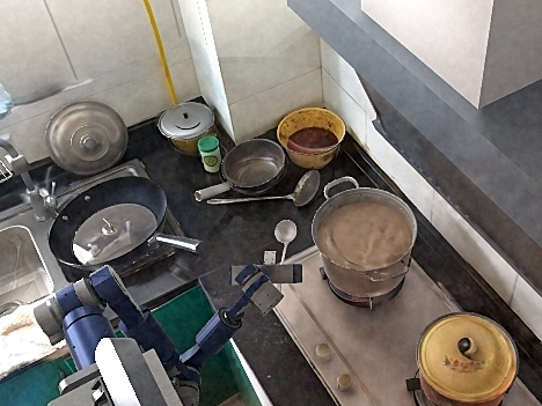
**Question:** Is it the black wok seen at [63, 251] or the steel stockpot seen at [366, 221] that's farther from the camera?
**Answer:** My answer is the black wok.

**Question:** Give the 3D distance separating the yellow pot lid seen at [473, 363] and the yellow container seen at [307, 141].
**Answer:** They're about 0.96 m apart.

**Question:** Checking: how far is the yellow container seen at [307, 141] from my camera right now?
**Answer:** Looks like 2.16 m.

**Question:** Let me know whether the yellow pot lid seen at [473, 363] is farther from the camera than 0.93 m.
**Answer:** yes

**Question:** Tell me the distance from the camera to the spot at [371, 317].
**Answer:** The depth is 1.75 m.

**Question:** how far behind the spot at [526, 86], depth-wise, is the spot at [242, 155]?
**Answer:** Around 1.14 m deeper.

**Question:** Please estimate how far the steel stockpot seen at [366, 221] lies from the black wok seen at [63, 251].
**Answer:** That's roughly 0.86 m.

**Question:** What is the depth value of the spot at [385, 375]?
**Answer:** Looks like 1.64 m.

